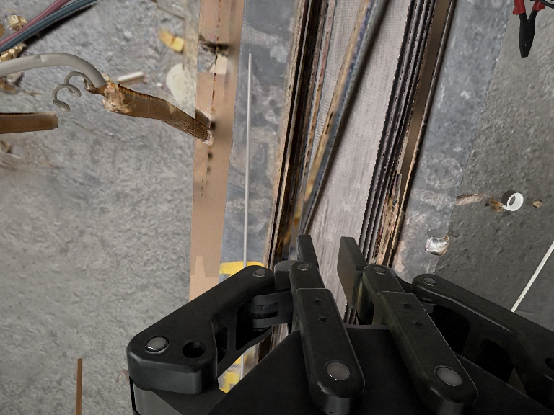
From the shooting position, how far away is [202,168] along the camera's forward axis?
0.31 metres

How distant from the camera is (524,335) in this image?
0.300 ft

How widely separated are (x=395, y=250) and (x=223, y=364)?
191 mm

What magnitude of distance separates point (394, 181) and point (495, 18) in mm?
125

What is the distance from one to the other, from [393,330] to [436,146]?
184 mm

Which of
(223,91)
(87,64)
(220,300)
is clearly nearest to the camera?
(220,300)

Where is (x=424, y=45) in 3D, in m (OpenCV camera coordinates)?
(0.104, -0.115, 0.218)

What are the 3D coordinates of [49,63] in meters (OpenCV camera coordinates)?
(-0.098, -0.062, 0.133)

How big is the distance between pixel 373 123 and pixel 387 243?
98 mm

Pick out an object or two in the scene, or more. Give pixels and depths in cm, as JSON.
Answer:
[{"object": "red handled pliers", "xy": [529, 27], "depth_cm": 64.1}, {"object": "thin grey rod", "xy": [251, 63], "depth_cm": 21.3}, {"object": "cream stick", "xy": [546, 256], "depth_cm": 88.3}]

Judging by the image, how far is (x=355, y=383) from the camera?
66 millimetres

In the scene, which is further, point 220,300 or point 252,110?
point 252,110

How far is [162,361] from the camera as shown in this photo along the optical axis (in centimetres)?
7.5

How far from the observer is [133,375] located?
7.8cm

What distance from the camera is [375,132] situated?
22.1 cm

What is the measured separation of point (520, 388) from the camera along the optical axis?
8.6 cm

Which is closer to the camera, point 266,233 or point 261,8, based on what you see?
point 261,8

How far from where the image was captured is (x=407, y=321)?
0.09m
